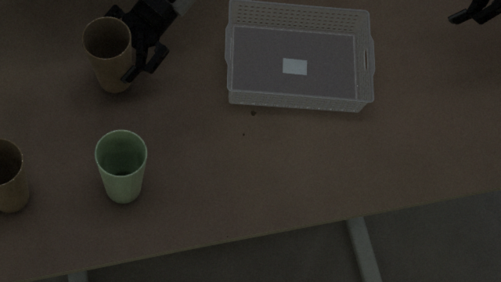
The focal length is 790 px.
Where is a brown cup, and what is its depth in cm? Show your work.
Pixel: (111, 42)
Edge pixels: (87, 55), (131, 54)
Apparent size = √((131 - 87)² + (55 - 54)²) = 44 px
Real size ≈ 8.1 cm
Depth = focal length × real size / apparent size = 790 × 8.1 / 44 = 145.4 cm
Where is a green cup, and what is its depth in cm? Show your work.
Pixel: (127, 157)
Edge pixels: (98, 166), (145, 166)
Apparent size = 145 - 98 = 47 px
Real size ≈ 7.9 cm
Depth = focal length × real size / apparent size = 790 × 7.9 / 47 = 132.8 cm
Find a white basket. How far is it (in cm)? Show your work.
Pixel: (264, 74)
Edge pixels: (224, 50), (374, 61)
Apparent size = √((374 - 224)² + (61 - 50)²) = 150 px
Real size ≈ 29.9 cm
Depth = focal length × real size / apparent size = 790 × 29.9 / 150 = 157.5 cm
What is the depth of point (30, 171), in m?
1.462
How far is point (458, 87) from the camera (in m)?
1.653
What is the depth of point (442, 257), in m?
2.480
